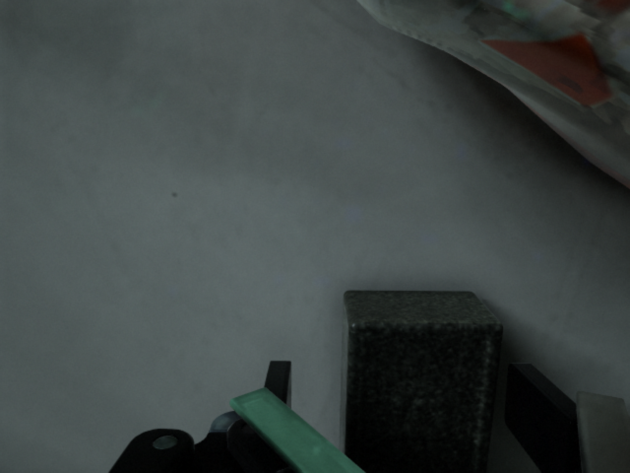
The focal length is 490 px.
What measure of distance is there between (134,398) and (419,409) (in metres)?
0.113

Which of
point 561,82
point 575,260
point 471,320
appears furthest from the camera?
point 575,260

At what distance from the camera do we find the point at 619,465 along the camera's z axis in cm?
8.7

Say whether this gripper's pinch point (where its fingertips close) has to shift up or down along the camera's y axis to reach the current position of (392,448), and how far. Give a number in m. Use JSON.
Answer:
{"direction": "down", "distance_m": 0.023}

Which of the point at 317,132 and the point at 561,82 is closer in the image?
the point at 561,82

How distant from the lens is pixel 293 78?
0.543 ft

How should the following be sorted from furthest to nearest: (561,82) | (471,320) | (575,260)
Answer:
(575,260) → (471,320) → (561,82)

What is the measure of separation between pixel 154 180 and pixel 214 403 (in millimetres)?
92

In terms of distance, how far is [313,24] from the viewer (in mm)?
161

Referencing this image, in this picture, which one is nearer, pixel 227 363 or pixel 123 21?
pixel 123 21

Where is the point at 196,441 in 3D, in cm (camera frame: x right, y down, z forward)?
(-4.9, 8.5, 20.0)

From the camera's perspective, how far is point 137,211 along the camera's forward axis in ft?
0.579

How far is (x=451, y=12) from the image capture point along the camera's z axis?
0.095 meters

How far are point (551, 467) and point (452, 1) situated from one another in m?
0.117

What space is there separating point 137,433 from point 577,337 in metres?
0.180

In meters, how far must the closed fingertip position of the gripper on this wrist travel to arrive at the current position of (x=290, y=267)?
0.054

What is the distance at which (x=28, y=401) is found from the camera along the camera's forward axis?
0.640 ft

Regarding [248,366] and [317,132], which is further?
[248,366]

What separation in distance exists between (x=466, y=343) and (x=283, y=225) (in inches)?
2.94

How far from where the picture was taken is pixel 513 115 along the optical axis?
16.9cm

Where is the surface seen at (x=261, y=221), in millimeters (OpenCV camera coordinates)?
(-20, -6, 178)

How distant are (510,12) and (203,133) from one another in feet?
0.360

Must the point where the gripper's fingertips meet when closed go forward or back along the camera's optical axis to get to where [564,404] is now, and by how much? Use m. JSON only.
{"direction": "back", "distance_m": 0.038}

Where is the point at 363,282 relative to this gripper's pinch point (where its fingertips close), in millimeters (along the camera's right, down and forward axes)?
(-9, -32, 18)

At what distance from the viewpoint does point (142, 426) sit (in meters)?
0.198

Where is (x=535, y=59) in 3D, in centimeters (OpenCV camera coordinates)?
(4.7, -3.8, 10.4)

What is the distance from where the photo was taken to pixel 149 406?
0.643 ft
